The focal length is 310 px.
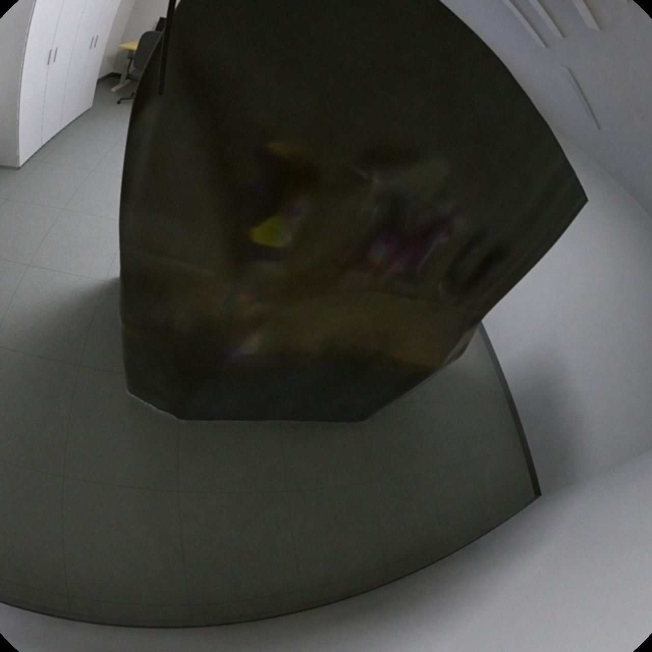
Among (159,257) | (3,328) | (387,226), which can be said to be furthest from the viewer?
(3,328)

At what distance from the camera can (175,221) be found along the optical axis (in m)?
0.722

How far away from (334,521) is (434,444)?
1160mm

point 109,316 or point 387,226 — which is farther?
point 109,316

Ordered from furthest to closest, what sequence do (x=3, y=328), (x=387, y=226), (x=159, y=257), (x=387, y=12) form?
1. (x=3, y=328)
2. (x=387, y=226)
3. (x=159, y=257)
4. (x=387, y=12)

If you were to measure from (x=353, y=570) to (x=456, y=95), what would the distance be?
2.256 m

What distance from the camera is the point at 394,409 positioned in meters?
2.318

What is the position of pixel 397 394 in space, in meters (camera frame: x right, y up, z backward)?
(0.422, -0.404, -1.773)

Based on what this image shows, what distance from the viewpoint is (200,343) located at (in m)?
0.967

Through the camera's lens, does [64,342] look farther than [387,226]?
Yes

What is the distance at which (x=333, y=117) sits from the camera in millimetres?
663

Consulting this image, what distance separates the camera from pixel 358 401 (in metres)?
1.747

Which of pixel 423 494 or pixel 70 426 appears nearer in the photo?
pixel 70 426

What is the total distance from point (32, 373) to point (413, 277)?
6.361 feet

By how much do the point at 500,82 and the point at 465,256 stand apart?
0.726m

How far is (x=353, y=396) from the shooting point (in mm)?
1673

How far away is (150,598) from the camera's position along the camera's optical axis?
33.62 inches

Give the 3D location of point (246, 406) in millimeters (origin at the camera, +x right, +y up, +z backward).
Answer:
(-398, -403, -1481)

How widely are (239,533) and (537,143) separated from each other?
86.10 inches

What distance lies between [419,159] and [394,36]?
0.380 meters

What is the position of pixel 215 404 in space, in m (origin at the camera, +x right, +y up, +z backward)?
(-0.522, -0.368, -1.360)

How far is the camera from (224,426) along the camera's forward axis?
1584mm

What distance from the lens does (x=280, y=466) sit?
1617 millimetres
